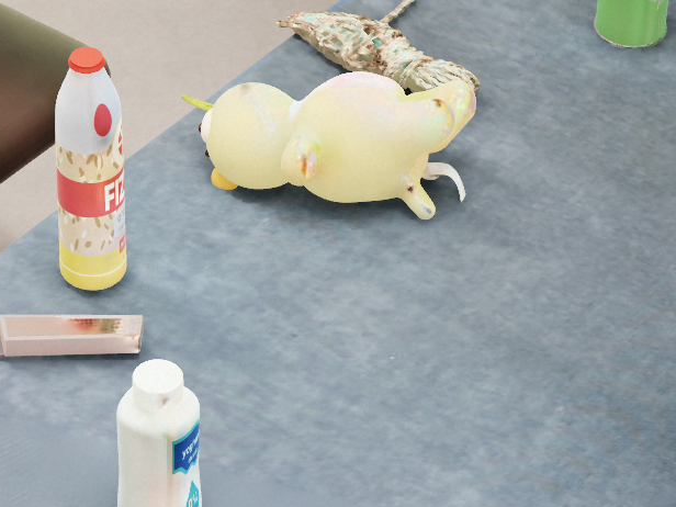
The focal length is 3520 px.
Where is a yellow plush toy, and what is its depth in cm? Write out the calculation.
Position in the image: (392, 131)
Endpoints: (198, 127), (440, 149)
Span in pixels = √((440 − 198)² + (149 − 127)²) = 243 px
True span ≈ 21.0 cm
Depth = focal length × true span ÷ span in pixels = 3520 × 21.0 ÷ 243 = 304.2 cm
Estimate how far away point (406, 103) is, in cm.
298.5
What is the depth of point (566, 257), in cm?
299.5
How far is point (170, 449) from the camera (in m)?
2.670
